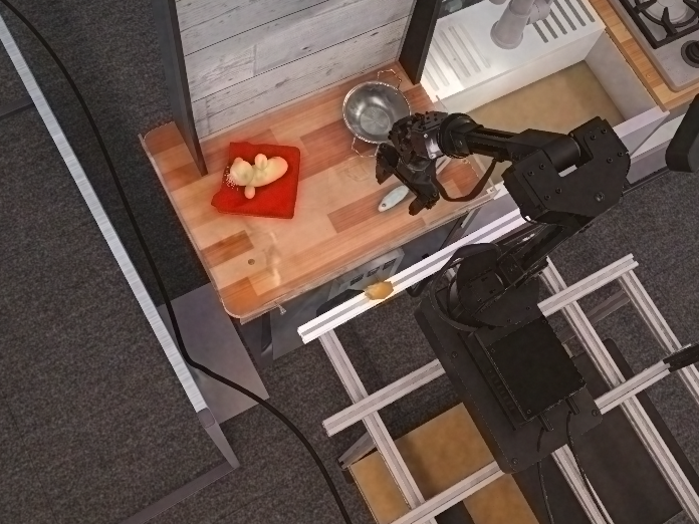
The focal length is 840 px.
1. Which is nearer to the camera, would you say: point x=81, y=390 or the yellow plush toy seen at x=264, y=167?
The yellow plush toy seen at x=264, y=167.
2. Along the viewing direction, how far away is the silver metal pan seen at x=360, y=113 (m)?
1.17 meters.
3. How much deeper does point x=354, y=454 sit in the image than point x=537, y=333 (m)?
0.32 meters.
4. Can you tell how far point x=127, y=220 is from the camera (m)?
1.64 meters.
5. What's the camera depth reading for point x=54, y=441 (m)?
1.50 meters.
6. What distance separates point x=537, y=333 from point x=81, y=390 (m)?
0.89 meters.
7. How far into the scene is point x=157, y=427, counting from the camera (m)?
1.53 meters.
